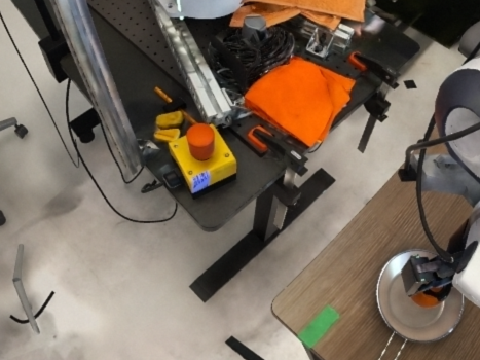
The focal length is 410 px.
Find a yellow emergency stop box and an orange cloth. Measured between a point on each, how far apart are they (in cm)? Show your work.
Yellow emergency stop box: at (204, 160), depth: about 55.8 cm
Orange cloth: at (322, 93), depth: about 68.6 cm
Offset across the image: about 21.2 cm
Depth offset = 68.6 - 55.8 = 12.8 cm
Straight-line distance = sqrt(offset across the image^2 + depth offset^2) = sqrt(21.2^2 + 12.8^2) = 24.8 cm
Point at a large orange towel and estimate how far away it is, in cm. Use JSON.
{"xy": [332, 5], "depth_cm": 75.8}
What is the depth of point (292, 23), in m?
0.78
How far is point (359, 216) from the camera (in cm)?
59.8
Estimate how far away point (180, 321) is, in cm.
113.3
